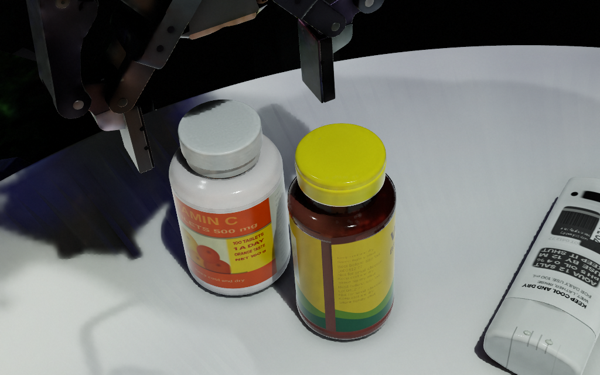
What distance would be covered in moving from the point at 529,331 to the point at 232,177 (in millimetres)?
155

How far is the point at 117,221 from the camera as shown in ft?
1.78

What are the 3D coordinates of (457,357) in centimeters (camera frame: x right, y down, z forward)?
(7.7, 8.3, 46.6)

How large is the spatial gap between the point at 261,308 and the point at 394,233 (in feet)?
0.30

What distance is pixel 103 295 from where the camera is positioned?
50.6 cm

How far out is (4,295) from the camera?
1.673ft

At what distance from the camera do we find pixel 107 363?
0.47 meters

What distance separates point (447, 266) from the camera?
0.51 m

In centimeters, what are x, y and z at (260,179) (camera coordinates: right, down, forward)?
(-1.9, -0.4, 45.3)

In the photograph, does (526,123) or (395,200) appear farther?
(526,123)

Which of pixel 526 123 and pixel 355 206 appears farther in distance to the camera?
pixel 526 123

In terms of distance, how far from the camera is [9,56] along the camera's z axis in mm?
875

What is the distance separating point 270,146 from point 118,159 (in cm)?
14.7

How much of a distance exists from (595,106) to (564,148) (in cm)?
4.5

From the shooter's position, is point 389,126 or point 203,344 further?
point 389,126

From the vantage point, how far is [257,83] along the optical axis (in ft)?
2.05

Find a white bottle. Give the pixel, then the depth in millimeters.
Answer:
[225,216], 454 millimeters

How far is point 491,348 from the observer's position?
17.78 inches
